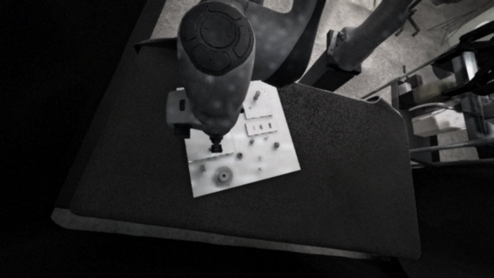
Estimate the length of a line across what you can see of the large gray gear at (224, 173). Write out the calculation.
Physical span: about 5.9 cm
Edges: (217, 183), (229, 168)
Apparent span = sqrt((229 - 217)^2 + (183 - 168)^2) = 19 px
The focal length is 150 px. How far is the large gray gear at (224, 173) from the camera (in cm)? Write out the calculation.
Distance = focal length * physical span / apparent span = 150 * 5.9 / 19 = 46.6 cm
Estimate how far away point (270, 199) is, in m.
0.531
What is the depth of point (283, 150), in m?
0.577
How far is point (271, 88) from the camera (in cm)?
63.3
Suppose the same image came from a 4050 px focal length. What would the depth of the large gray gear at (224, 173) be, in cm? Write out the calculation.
Distance = focal length * physical span / apparent span = 4050 * 5.9 / 19 = 1257.6 cm
